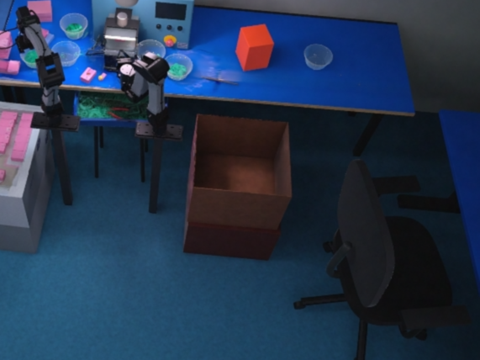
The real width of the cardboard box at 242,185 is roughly 0.46 metres.
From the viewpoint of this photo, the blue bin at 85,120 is 2.81 metres away.
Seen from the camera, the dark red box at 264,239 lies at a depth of 2.98 metres.
